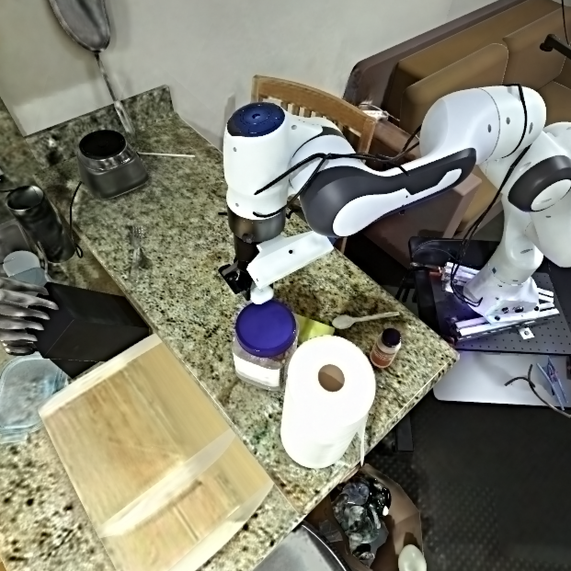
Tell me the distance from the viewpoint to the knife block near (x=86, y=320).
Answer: 87.7cm
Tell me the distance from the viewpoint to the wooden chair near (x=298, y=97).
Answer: 145.7cm
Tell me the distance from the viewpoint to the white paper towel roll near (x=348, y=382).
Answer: 60.2cm
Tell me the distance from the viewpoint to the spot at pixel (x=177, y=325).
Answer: 96.4cm
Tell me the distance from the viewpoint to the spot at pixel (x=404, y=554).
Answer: 120.2cm
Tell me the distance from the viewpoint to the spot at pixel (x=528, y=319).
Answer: 119.3cm
